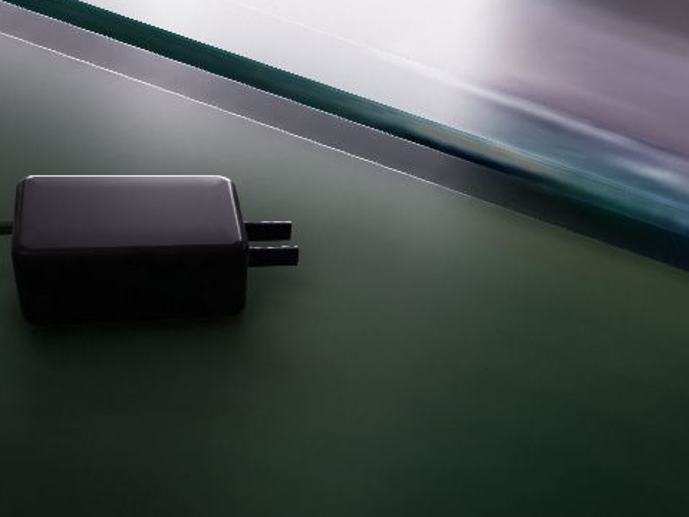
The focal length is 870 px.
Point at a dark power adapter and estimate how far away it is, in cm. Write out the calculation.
Location: (190, 231)
Endpoints: (11, 251), (298, 251)
Size in pixels = 298 - 11 = 287 px
Real size: about 7.6 cm
Distance from the camera = focal length * real size / size in pixels = 870 * 7.6 / 287 = 23.0 cm
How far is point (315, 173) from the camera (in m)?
0.32
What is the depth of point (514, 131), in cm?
36.1
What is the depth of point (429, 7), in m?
0.45
